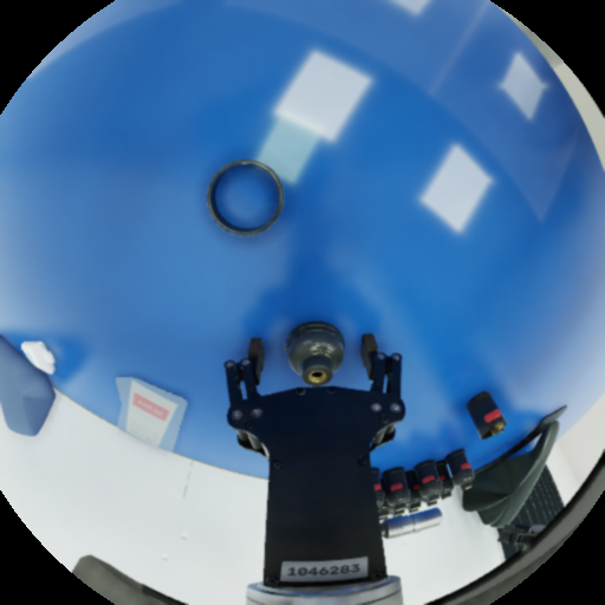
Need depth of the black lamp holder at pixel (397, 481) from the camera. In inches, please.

11.5 in

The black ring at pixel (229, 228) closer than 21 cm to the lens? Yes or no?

yes

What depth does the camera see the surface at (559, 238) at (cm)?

12.3 cm

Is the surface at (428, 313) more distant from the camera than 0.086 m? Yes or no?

yes

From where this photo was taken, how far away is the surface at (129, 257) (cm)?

13.6 cm

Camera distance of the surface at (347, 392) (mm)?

121 mm

